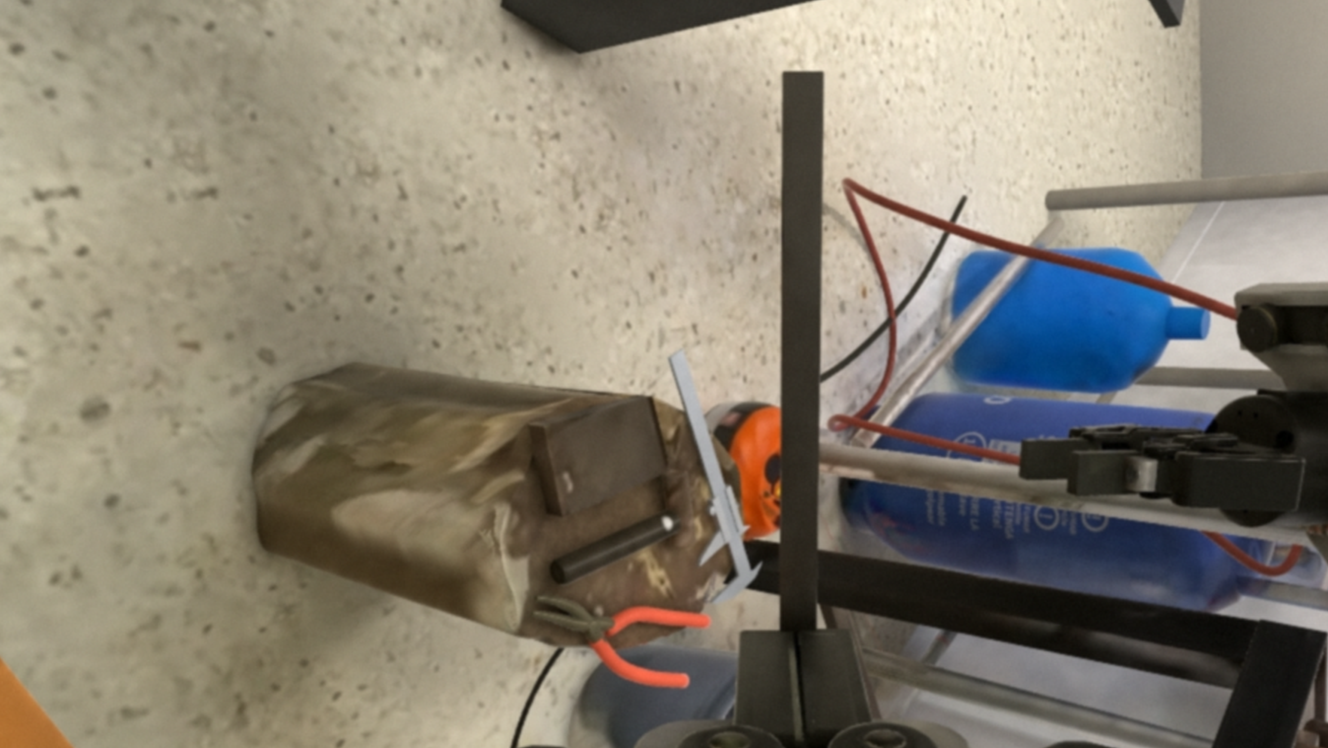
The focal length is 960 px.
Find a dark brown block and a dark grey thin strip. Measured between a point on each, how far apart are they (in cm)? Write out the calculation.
Dark brown block: pixel (579, 470), depth: about 68.0 cm
Dark grey thin strip: pixel (798, 209), depth: about 13.1 cm
Gap in the image plane: about 13.7 cm
Depth gap = 68.0 - 13.1 = 54.9 cm
Distance = sqrt(gap in the image plane^2 + depth gap^2) = sqrt(13.7^2 + 54.9^2) = 56.6 cm
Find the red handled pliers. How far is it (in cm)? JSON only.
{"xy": [626, 671], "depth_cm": 75.3}
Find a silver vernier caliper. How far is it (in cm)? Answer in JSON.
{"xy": [728, 517], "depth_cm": 83.6}
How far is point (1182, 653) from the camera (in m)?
0.909
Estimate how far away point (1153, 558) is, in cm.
131.9
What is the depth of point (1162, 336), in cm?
171.0
